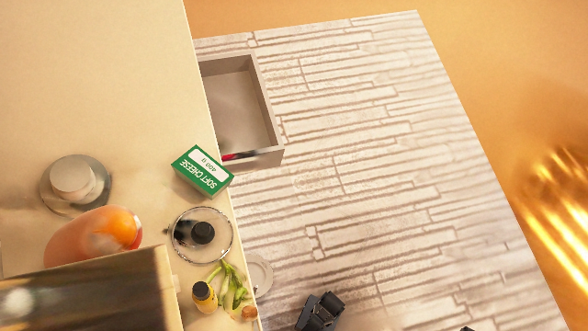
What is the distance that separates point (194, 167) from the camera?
1.564 meters

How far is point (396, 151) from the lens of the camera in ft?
8.887

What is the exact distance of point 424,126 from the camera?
279.6 cm

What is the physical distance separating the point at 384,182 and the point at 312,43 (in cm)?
82.0

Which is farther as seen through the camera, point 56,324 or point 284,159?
point 284,159

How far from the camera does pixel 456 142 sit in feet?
9.119

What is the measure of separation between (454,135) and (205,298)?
1.805m

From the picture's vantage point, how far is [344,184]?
259.0 cm

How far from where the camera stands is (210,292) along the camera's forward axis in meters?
1.375

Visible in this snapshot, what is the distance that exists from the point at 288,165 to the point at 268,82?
17.91 inches

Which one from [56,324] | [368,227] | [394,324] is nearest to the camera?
[56,324]

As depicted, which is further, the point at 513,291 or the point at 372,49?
the point at 372,49

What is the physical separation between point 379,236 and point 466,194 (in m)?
0.484

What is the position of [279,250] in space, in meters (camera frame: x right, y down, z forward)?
(-0.059, 0.355, 2.407)

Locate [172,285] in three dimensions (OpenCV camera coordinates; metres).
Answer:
(-0.253, 0.249, 1.195)

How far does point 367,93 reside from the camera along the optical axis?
283.5cm

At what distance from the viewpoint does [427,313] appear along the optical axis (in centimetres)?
237.8

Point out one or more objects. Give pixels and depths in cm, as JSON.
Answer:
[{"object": "green container", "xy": [208, 176], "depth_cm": 155.9}, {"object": "glass pot lid", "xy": [210, 235], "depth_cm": 151.9}, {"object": "yellow mustard bottle", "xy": [201, 304], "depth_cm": 137.1}]
